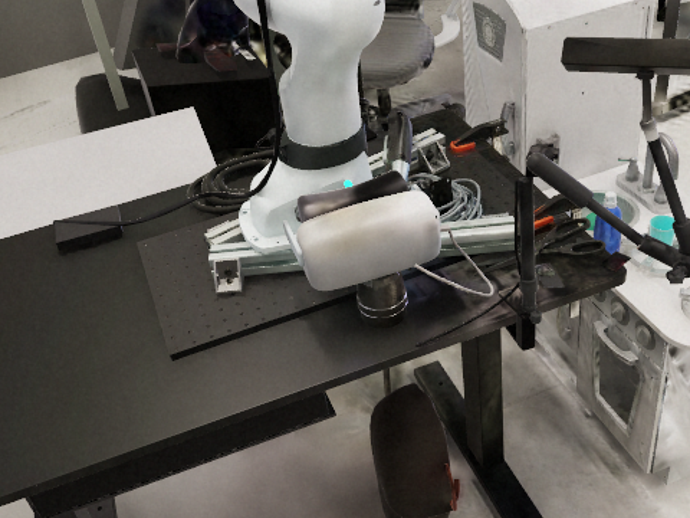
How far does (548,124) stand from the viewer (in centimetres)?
168.8

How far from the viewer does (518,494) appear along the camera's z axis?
1662mm

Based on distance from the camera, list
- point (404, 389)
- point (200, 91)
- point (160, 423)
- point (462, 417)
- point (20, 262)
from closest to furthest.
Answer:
point (160, 423), point (20, 262), point (404, 389), point (462, 417), point (200, 91)

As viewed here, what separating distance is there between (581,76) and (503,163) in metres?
0.369

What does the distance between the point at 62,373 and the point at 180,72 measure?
5.466 ft

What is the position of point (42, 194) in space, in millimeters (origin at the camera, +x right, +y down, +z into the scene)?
(-617, -130, 1657)

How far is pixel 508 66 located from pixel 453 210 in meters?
0.520

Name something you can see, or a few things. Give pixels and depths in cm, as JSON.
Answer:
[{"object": "toy oven door", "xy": [628, 383], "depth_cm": 159.3}, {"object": "coiled grey cable", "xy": [456, 202], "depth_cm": 128.2}, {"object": "dark grey cylinder", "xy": [381, 294], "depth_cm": 108.3}, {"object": "rucksack", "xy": [414, 479], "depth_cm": 145.5}]

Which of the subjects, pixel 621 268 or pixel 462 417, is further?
pixel 462 417

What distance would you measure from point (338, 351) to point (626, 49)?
1.718 ft

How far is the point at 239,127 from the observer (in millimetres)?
2609

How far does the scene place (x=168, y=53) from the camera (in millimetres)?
2755

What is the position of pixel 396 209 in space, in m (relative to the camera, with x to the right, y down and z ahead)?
(0.066, -0.064, 1.046)

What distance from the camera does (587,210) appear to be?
5.787ft

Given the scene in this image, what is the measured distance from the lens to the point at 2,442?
3.437 ft

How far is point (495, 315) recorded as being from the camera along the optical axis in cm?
111.4

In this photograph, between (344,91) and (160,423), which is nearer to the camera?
(160,423)

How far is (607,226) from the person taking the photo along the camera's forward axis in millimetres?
1525
